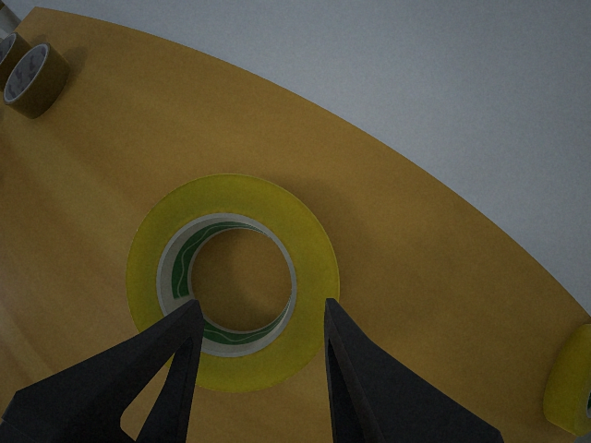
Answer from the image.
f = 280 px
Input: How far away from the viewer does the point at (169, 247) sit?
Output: It's about 15.1cm away.
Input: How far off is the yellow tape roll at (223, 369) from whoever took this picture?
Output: 14.1cm or so.
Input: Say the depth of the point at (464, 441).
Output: About 2.8cm from the camera.
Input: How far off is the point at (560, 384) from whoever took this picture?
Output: 16.2cm.
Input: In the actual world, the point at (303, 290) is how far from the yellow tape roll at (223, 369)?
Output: Somewhere around 6.6cm.
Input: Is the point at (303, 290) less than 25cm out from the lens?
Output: Yes.
